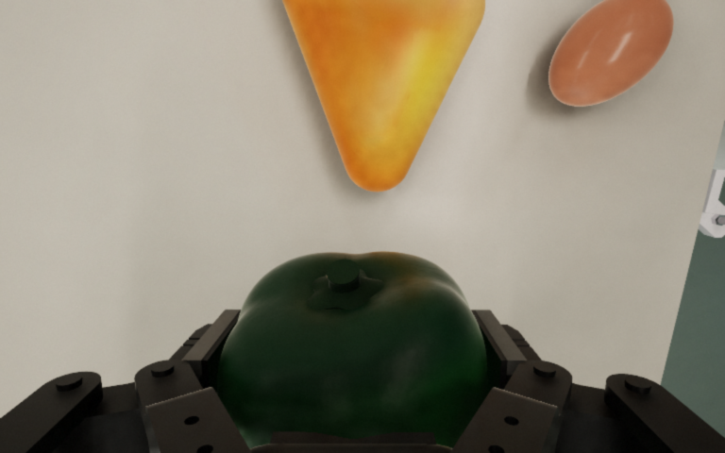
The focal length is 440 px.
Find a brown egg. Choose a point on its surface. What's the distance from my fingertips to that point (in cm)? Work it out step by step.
Where the fingertips would meet: pixel (357, 333), depth: about 15.1 cm
Brown egg: pixel (629, 48), depth: about 19.5 cm
Forward = object depth - fingertip depth = 19.5 - 15.1 = 4.4 cm
Right of the fingertips: about 12.0 cm
Down from the fingertips: about -11.6 cm
Total distance = sqrt(forward^2 + right^2 + down^2) = sqrt(4.4^2 + 12.0^2 + (-11.6)^2) = 17.3 cm
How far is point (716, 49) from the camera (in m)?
0.236
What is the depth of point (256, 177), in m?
0.246
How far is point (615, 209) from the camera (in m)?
0.252
